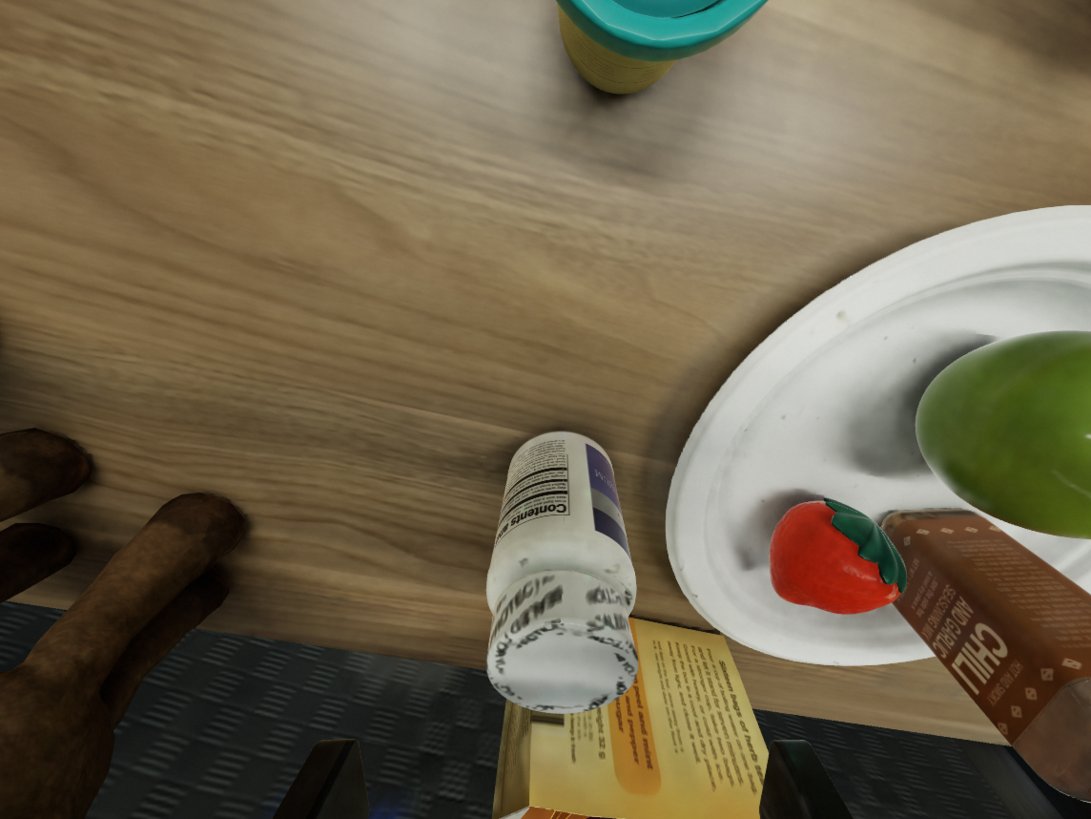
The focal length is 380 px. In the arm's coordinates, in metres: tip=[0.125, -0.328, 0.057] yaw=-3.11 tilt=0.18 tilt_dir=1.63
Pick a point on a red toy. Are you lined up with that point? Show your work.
Red toy: at (810, 542)
Spot straight below the gripper: (563, 660)
Gap right in the image ≈ 0.098 m
Gap up in the image ≈ -0.016 m, after correcting for the viewing angle (in raw pixels, the point is above the landing spot)
Image right, in the arm's axes = (cos(yaw), sin(yaw)) = (cos(-3.11), sin(-3.11)) = (-1.000, -0.032)
Image up, in the arm's axes = (-sin(yaw), cos(yaw)) = (0.032, -1.000)
Move = gap right × image right + gap up × image up = 0.098 × (-1.000, -0.032) + (-0.016) × (0.032, -1.000) = (-0.099, 0.013) m
Target = tip + move = (0.125, -0.328) + (-0.099, 0.013) = (0.026, -0.315) m
Length of the move = √((-0.099)² + 0.013²) = 0.100 m
Lined up (within 0.02 m)? 0.100 ≥ 0.02, so no
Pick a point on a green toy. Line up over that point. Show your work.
Green toy: at (1079, 411)
Spot straight below the gripper: (563, 660)
Gap right in the image ≈ 0.135 m
Gap up in the image ≈ 0.054 m
Image right, in the arm's axes = (cos(yaw), sin(yaw)) = (cos(-3.11), sin(-3.11)) = (-1.000, -0.032)
Image up, in the arm's axes = (-sin(yaw), cos(yaw)) = (0.032, -1.000)
Move = gap right × image right + gap up × image up = 0.135 × (-1.000, -0.032) + 0.054 × (0.032, -1.000) = (-0.133, -0.058) m
Target = tip + move = (0.125, -0.328) + (-0.133, -0.058) = (-0.008, -0.386) m
Length of the move = √((-0.133)² + (-0.058)²) = 0.145 m
Lined up before the move (within 0.02 m)? 0.145 ≥ 0.02, so no
